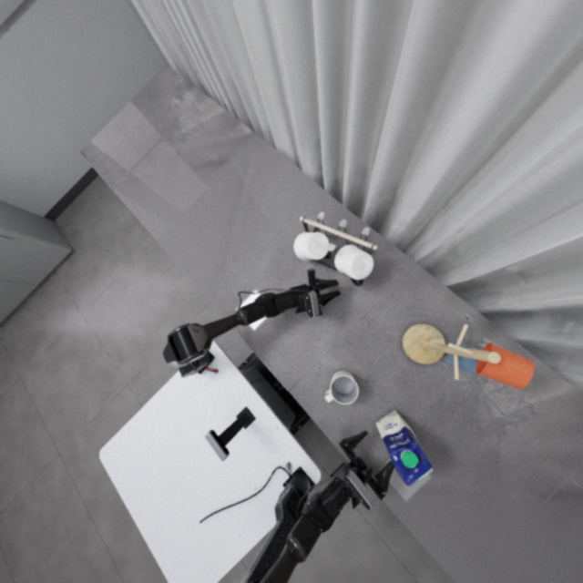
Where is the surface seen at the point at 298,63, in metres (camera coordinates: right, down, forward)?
(0.017, -0.556, 0.560)

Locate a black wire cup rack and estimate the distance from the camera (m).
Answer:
(366,229), 0.690 m

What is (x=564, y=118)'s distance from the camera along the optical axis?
0.290 meters

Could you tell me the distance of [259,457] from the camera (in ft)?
2.898

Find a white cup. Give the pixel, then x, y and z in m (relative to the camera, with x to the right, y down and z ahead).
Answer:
[346, 263], at (0.165, -0.083, 0.688)

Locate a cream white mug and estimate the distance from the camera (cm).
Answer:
(345,392), 76.7 cm

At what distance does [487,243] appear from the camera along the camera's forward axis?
0.536m

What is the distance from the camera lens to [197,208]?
1.004m

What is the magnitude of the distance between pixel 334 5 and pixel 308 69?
179mm

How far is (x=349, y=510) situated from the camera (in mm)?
1434

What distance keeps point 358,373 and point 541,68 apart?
74.2 cm

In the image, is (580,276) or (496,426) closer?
(580,276)

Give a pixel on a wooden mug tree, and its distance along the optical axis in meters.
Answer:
(429, 347), 0.676 meters

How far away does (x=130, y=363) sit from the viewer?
6.179 ft

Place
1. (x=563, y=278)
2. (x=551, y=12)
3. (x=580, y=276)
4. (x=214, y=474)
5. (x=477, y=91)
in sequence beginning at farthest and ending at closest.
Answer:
(x=214, y=474) → (x=563, y=278) → (x=580, y=276) → (x=477, y=91) → (x=551, y=12)

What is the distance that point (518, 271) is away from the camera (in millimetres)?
588

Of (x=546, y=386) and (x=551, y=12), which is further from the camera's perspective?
(x=546, y=386)

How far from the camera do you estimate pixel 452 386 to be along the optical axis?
2.356ft

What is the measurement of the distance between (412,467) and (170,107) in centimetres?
168.4

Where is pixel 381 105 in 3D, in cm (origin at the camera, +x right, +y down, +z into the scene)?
(20.4, -42.4, 52.3)

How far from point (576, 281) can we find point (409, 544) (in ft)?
5.757

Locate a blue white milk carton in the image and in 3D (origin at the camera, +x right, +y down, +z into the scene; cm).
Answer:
(393, 431), at (28.1, 38.7, 63.7)
